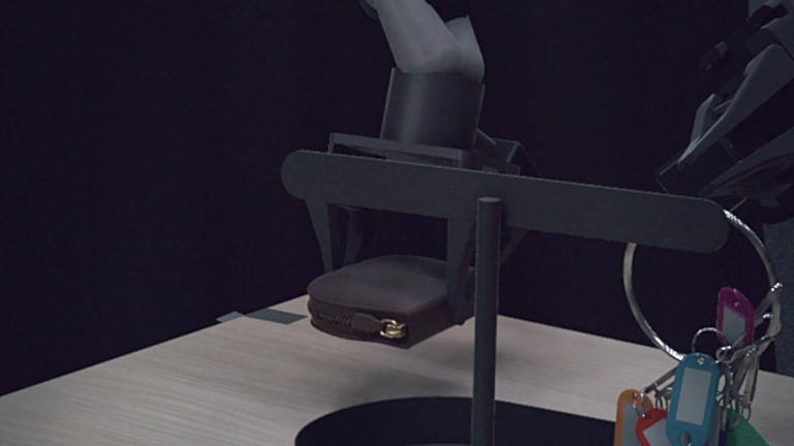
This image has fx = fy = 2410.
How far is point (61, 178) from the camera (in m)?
2.74
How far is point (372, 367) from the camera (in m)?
1.53
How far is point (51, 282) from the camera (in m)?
2.76
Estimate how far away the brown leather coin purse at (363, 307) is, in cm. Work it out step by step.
Physical size ≈ 8.1 cm
Opposite edges: (311, 315), (446, 295)
Size in the image = √((446 − 311)² + (315 − 295)²) = 136 px
Depth = focal length × physical size / size in the image = 2410 × 8.1 / 136 = 143.5 cm
